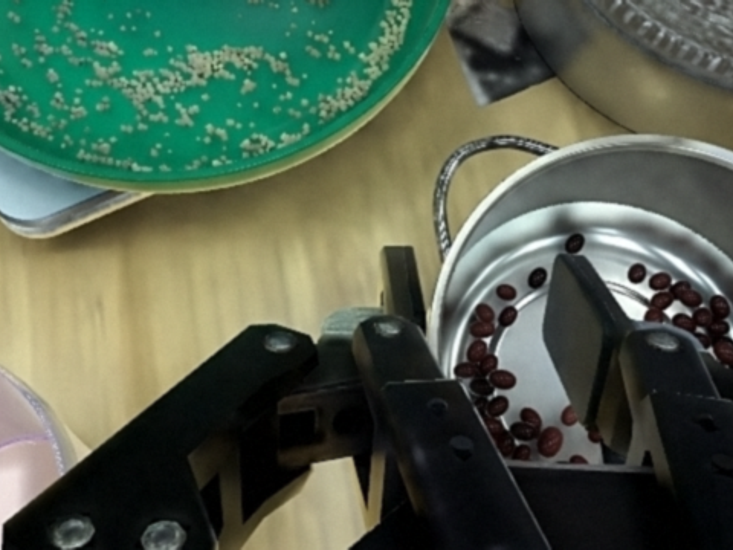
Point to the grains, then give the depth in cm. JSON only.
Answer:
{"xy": [141, 98], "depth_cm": 23.7}

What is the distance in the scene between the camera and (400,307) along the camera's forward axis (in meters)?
0.139

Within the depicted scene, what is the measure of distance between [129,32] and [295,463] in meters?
0.180

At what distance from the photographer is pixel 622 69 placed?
25.4 centimetres

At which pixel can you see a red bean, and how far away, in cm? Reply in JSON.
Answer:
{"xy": [477, 347], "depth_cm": 23.8}

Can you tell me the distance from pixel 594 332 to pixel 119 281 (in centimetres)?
16.4

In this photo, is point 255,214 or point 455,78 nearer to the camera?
point 255,214

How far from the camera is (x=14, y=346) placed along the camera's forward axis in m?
0.238

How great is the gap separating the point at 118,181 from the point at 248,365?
113 millimetres

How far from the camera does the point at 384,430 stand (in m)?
0.104

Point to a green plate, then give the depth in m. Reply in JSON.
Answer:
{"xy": [356, 23], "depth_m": 0.254}

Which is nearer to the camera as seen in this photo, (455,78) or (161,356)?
(161,356)

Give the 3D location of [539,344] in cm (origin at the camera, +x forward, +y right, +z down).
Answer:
(24.4, 5.6, 2.2)

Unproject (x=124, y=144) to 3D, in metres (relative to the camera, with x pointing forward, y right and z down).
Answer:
(0.234, -0.077, -0.042)

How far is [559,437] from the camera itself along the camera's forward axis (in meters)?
0.230

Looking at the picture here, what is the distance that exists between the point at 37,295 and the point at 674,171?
0.203 m

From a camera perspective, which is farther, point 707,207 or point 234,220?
point 234,220

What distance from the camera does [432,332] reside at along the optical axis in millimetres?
189

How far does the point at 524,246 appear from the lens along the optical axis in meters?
0.252

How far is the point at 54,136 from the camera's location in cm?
23.2
